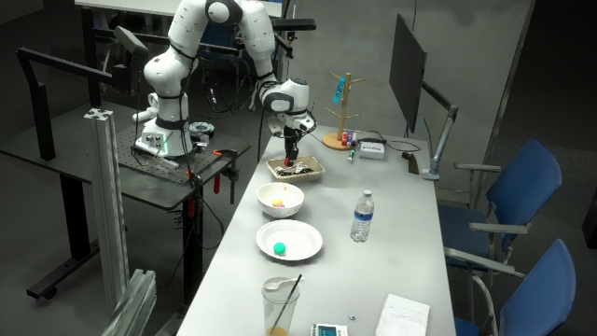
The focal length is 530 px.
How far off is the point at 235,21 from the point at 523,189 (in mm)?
1504

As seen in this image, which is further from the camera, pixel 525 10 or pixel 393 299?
pixel 525 10

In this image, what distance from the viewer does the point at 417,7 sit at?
2900 millimetres

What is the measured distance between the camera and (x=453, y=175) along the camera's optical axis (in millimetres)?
3342

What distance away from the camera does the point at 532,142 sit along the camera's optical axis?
8.095 ft

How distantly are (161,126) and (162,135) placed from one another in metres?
0.036

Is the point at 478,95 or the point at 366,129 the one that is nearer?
the point at 478,95

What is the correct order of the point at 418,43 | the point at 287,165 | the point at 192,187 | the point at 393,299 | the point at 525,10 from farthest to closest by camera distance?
the point at 525,10 > the point at 418,43 > the point at 287,165 > the point at 192,187 > the point at 393,299

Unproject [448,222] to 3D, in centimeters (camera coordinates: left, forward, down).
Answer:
(-73.0, 256.8, 26.6)

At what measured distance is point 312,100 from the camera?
3.246m

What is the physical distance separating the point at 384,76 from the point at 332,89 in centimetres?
32.1

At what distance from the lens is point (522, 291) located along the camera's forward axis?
181.6 cm

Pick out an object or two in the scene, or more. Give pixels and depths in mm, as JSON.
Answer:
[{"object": "chair", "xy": [552, 280], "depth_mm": 1646}, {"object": "white box", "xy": [370, 152], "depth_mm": 2407}, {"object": "plastic cup", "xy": [281, 327], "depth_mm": 1368}, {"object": "white bowl", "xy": [292, 204], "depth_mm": 1996}]

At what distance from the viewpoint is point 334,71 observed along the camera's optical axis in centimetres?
313.9

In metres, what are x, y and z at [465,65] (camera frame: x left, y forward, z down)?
(-0.951, 3.009, -0.583)

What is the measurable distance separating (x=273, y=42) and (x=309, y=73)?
1353 mm

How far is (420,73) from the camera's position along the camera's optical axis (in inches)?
86.90

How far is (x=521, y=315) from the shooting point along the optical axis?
1721 mm
